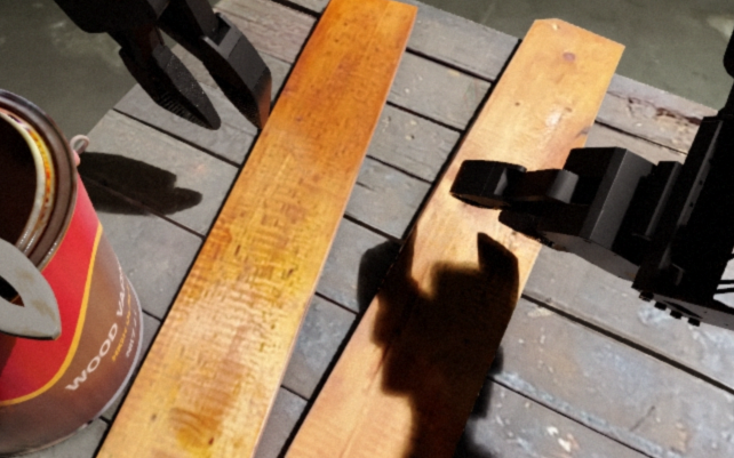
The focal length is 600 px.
Please determine whether the surface at (x=279, y=18) is closer to the camera than the surface at (x=380, y=420).
(A) Yes
(B) No
(B)
From this vantage point, how far off is the surface at (x=255, y=160)?
(A) 154 millimetres
(B) 82 millimetres
(C) 543 millimetres
(D) 290 millimetres
(C)
From where this photo was taken, how far away is the surface at (x=290, y=105)?
(A) 582 millimetres
(B) 1212 millimetres
(C) 2522 millimetres
(D) 280 millimetres
(A)
How far does the camera sit from the surface at (x=70, y=195)?
(A) 303 millimetres
(B) 147 millimetres
(C) 71 millimetres
(D) 624 millimetres
(A)
Say the depth of the surface at (x=608, y=419).
(A) 103 millimetres
(B) 482 millimetres
(C) 223 millimetres
(D) 47 millimetres
(B)
what depth is the surface at (x=552, y=433) at
(A) 471 millimetres
(B) 261 millimetres
(A)
Estimate, in the real 3D scene, the distance from the surface at (x=255, y=160) to the surface at (x=70, y=195).
(A) 157 millimetres
(B) 61 millimetres
(C) 251 millimetres
(D) 98 millimetres
(C)
